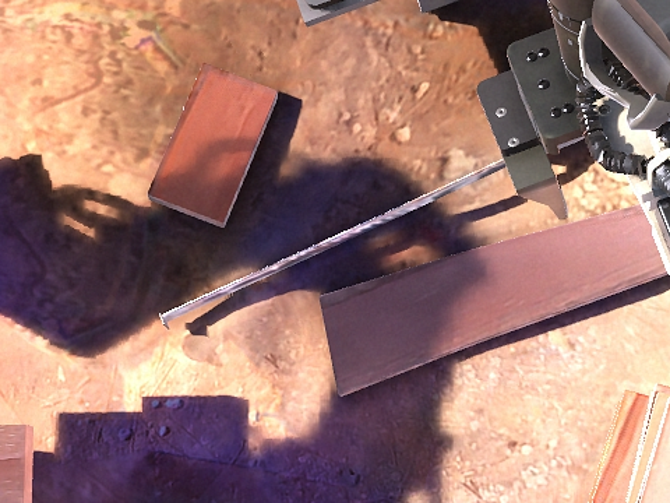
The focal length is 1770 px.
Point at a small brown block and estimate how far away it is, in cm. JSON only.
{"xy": [205, 185], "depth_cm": 134.3}
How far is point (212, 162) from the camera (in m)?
1.347
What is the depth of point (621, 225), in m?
1.343
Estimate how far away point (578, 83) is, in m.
0.811
